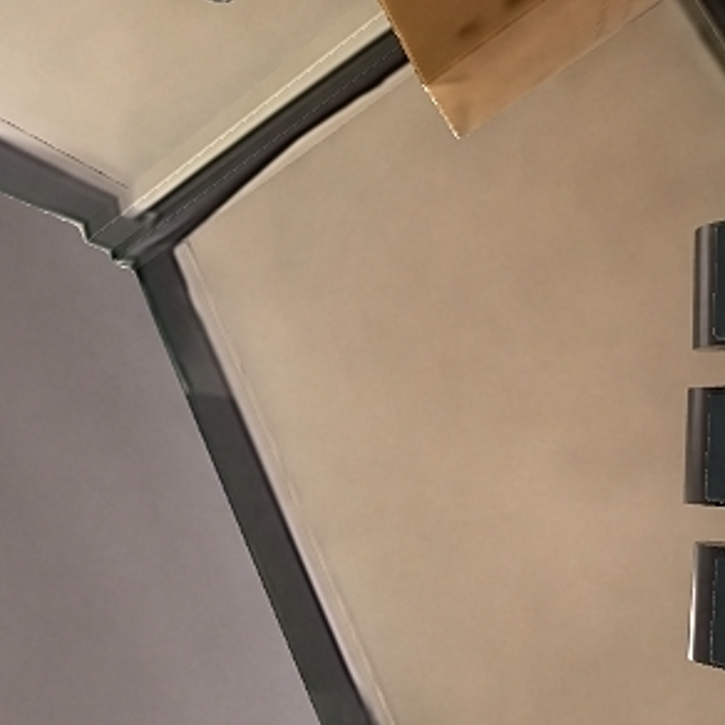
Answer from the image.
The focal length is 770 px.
i need the depth for point x=517, y=50
In cm, please.
18.8 cm, roughly.
Ranking point x=510, y=11 and point x=612, y=8 by distance from the camera, which comes out farther?
The more distant is point x=612, y=8.
Determine the distance from point x=723, y=624 to point x=425, y=28. In cm, please.
Roughly 13.4 cm.
How far does the camera sit from point x=723, y=547 in cm?
Somewhere near 15.4 cm.
Tell me by how much point x=510, y=33 is farther from the camera than point x=723, y=624. In cm, please.
2.5 cm, approximately.
